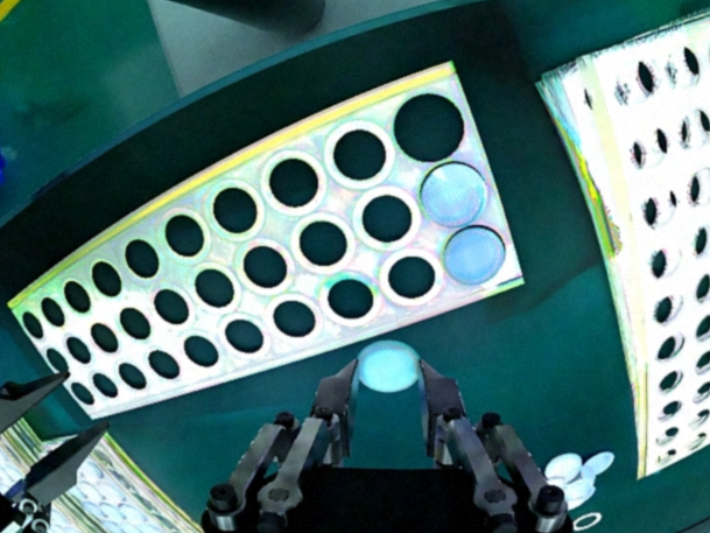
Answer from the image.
quick check: the spot at pixel (371, 313) or the spot at pixel (597, 174) closer to cam?
=> The spot at pixel (597, 174).
From where this photo was taken, how far away is the white holed sheet near (294, 140) (millimetres)?
=> 190 mm.
Identify whichever of the white perforated sheet near (617, 125) and the spot at pixel (234, 299) lies farther from the camera.
=> The spot at pixel (234, 299).
Which is further off, the spot at pixel (49, 472) or the spot at pixel (682, 331)?
=> The spot at pixel (682, 331).
What is the Euclidean distance between the white perforated sheet near (617, 125) and the small round disc near (386, 360) (millimetres)?
=> 162 mm.
does the camera sit more than 400 mm from the small round disc near (386, 360)
=> No.
Quick one: depth of the spot at pixel (669, 297) (millimetres)?
=> 207 mm.
the depth at the spot at pixel (691, 367) (millimetres)?
=> 224 mm.
